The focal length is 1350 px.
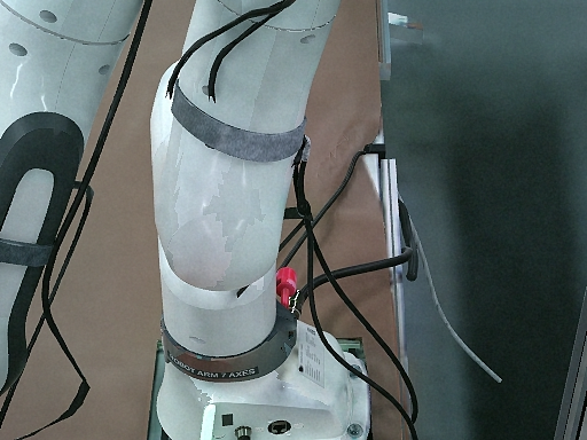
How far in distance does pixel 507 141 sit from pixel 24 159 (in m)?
2.097

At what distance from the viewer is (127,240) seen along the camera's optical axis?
1.634 m

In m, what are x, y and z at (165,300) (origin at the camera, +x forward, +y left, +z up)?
(1.285, 0.121, -0.077)

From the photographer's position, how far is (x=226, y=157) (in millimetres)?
1094

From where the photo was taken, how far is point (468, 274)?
262.3cm

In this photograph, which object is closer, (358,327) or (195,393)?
(195,393)

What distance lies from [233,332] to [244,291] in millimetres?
49

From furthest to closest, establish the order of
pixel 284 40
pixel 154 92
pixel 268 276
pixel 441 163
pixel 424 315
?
pixel 441 163 > pixel 424 315 > pixel 154 92 > pixel 268 276 > pixel 284 40

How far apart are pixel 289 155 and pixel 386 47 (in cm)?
83.1

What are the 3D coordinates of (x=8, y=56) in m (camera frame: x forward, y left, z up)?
(0.910, 0.191, 0.110)

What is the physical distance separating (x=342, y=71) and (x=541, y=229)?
97.0 centimetres

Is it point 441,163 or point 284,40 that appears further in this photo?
point 441,163

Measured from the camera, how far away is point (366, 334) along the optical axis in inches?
60.00

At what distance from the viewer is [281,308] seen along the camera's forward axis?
1343 millimetres

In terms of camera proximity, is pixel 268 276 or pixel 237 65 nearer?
pixel 237 65

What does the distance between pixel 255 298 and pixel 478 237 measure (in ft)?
4.904

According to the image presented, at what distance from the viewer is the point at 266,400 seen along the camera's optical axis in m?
1.333

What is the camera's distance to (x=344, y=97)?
182.5 cm

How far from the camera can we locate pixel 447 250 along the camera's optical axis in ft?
8.761

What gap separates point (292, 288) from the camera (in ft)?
4.489

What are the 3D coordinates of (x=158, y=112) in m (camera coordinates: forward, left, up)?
(1.206, 0.120, 0.095)

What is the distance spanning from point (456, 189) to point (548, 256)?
0.830 feet

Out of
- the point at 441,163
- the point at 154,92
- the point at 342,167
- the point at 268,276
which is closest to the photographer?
the point at 268,276
